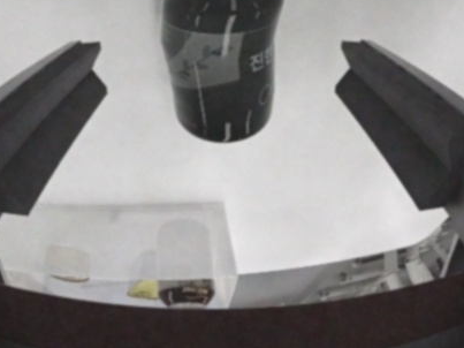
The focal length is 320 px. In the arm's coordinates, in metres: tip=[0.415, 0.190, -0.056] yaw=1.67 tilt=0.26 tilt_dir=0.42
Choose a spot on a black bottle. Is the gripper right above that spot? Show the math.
Black bottle: at (238, 63)
Going straight down, the gripper lands at: (215, 22)
Gap right in the picture ≈ 0.012 m
Gap up in the picture ≈ -0.023 m
Picture right, in the arm's axes = (cos(yaw), sin(yaw)) = (cos(1.67), sin(1.67)) = (-0.099, 0.995)
Picture up, in the arm's axes = (-sin(yaw), cos(yaw)) = (-0.995, -0.099)
Move = gap right × picture right + gap up × picture up = 0.012 × (-0.099, 0.995) + (-0.023) × (-0.995, -0.099) = (0.022, 0.014) m
New position = tip + move = (0.415, 0.190) + (0.022, 0.014) = (0.437, 0.204) m
Distance to move = √(0.022² + 0.014²) = 0.026 m
Lined up (within 0.02 m)? 0.026 ≥ 0.02, so no
